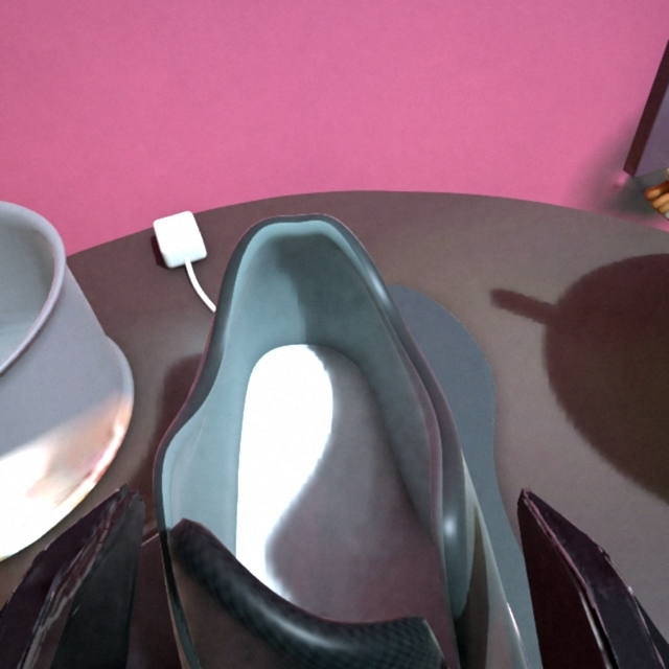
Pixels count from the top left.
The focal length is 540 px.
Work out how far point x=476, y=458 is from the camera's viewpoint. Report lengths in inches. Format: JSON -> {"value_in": 10.5}
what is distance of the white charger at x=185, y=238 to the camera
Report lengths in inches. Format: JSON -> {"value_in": 15.0}
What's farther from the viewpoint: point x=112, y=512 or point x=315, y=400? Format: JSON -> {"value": "point x=315, y=400"}
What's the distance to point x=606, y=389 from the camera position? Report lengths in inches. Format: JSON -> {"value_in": 11.5}
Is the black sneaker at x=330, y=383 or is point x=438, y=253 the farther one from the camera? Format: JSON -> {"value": "point x=438, y=253"}
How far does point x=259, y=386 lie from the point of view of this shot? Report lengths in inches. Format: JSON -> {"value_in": 9.7}
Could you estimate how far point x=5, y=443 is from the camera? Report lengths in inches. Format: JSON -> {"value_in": 8.8}
